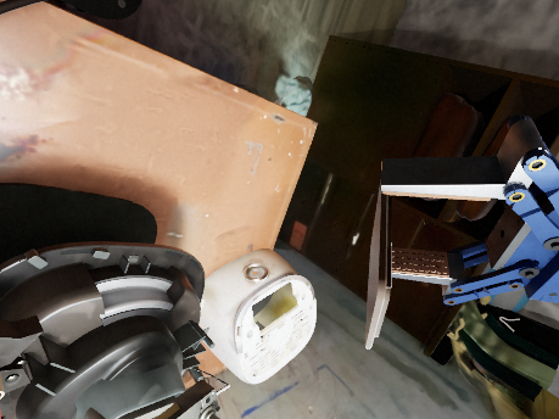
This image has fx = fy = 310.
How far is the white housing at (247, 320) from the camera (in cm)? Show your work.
Physical size ≈ 21.5 cm
Opposite edges: (214, 354), (297, 271)
Size in the image = √((297 - 214)² + (354 - 271)²) = 117 px
Depth = focal length × physical size / size in the image = 310 × 21.5 / 117 = 57.0 cm
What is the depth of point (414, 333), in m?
1.20
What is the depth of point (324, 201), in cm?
142.0
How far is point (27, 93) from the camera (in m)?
0.28
